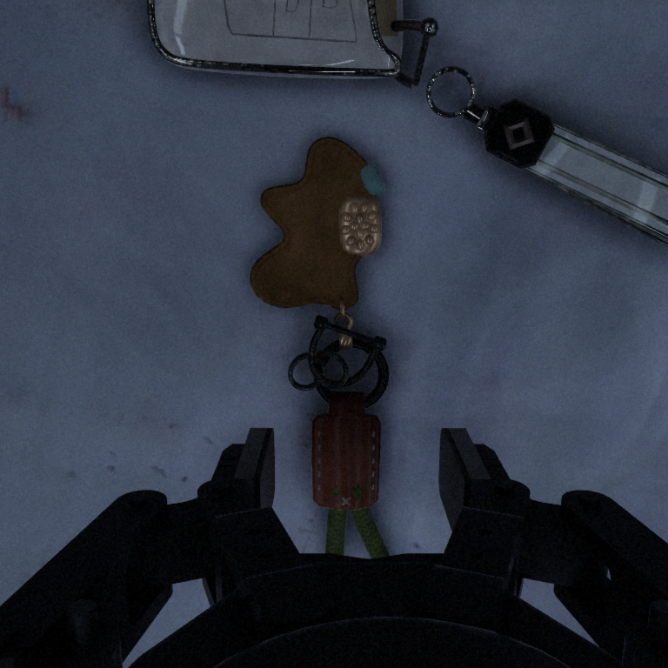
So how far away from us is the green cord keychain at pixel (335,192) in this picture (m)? 0.22
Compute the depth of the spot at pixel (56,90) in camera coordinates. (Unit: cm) 21
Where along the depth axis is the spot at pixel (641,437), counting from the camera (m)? 0.24
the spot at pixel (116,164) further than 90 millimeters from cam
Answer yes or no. Yes.
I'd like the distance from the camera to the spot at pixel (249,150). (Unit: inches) 9
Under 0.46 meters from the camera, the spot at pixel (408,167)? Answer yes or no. Yes.
